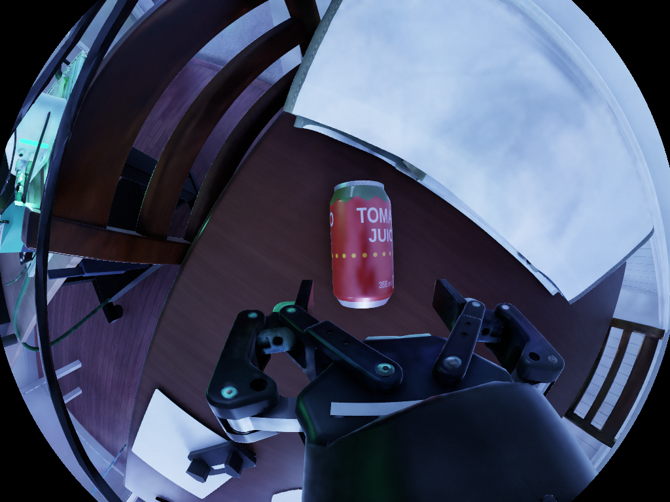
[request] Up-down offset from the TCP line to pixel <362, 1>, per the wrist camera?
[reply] It's 268 millimetres up.
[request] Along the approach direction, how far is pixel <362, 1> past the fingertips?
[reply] 50 millimetres forward.
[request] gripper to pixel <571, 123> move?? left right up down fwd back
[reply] It needs 233 millimetres to the right, 168 millimetres up and 17 millimetres forward.
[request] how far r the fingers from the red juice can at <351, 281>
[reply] About 54 millimetres from the red juice can.
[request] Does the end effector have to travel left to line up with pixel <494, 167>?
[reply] no
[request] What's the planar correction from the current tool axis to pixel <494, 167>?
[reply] In the gripper's own frame, pointing the fingers straight at pixel <494, 167> calls for a shift of 135 millimetres to the right and 98 millimetres up.
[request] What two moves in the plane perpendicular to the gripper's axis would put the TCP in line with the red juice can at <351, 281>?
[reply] The alignment correction needed for the red juice can at <351, 281> in the gripper frame is 12 millimetres to the left and 19 millimetres down.
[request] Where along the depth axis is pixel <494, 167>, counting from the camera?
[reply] Somewhere near 193 millimetres.
